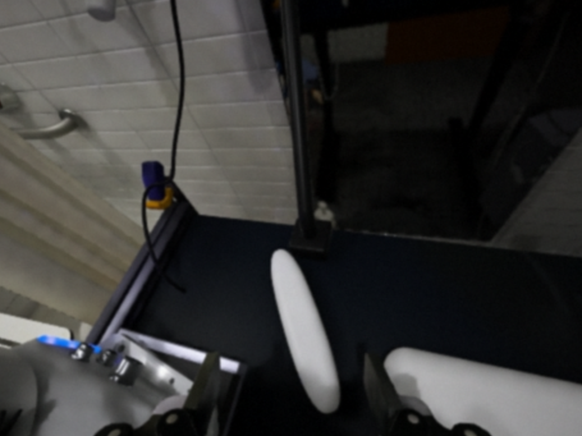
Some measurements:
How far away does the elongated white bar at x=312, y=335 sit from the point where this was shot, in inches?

About 11 inches

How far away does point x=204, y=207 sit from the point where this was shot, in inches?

About 45 inches

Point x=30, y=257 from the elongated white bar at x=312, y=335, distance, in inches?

About 30 inches

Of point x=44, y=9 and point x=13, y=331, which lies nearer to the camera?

Point x=44, y=9

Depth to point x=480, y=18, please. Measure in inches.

About 17 inches

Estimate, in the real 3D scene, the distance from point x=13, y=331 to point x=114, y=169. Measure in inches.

About 25 inches

